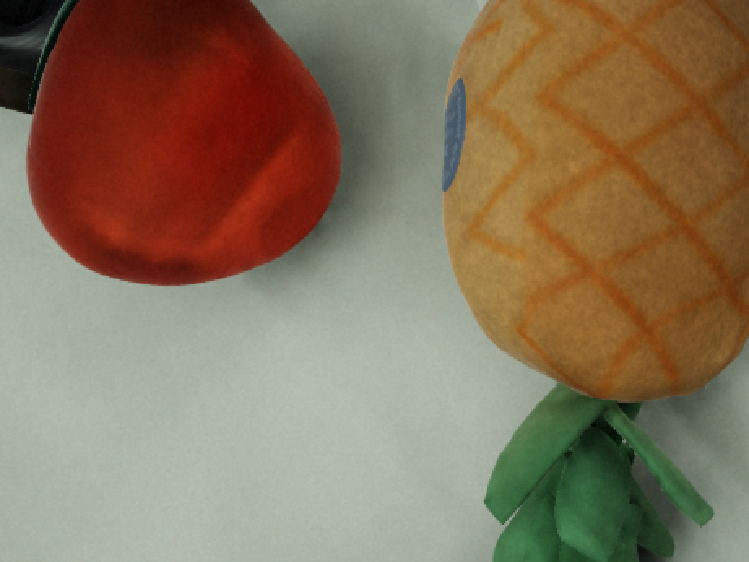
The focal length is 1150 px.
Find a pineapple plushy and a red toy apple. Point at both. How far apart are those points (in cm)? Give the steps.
Pineapple plushy: pixel (601, 80), depth ≈ 22.0 cm
Red toy apple: pixel (127, 127), depth ≈ 26.3 cm
Gap across the image ≈ 10.5 cm
Depth gap = 26.3 - 22.0 = 4.3 cm
Distance = sqrt(gap across the image^2 + depth gap^2) = sqrt(10.5^2 + 4.3^2) = 11.3 cm
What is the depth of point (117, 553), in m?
0.348
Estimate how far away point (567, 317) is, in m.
0.233
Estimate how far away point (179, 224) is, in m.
0.274
